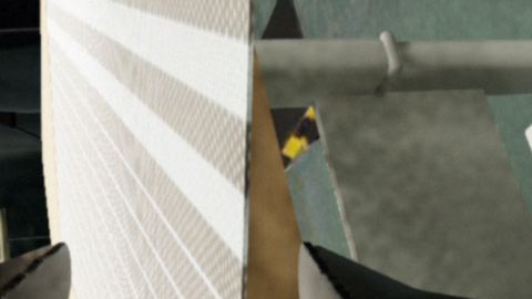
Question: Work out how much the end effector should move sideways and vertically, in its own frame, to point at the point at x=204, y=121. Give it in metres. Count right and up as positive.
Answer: (0.002, 0.012)

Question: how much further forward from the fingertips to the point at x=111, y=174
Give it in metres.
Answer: 0.159

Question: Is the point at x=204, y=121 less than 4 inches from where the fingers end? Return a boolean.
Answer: true

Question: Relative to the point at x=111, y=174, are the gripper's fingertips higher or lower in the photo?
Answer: lower

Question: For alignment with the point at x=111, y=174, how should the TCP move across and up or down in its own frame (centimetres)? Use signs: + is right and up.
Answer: (-3.2, -2.9)

